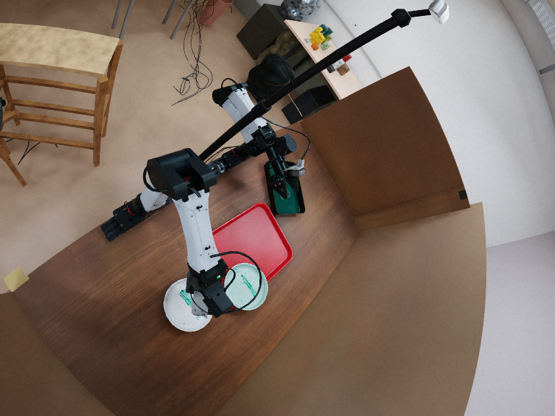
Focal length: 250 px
camera-to-point at 142,260 distance: 73.4 centimeters
camera range to the point at 349,232: 148.4 centimeters
the point at 397,162 range from camera: 119.4 centimeters
front-most of the point at 269,175, the point at 310,365: The point at 310,365
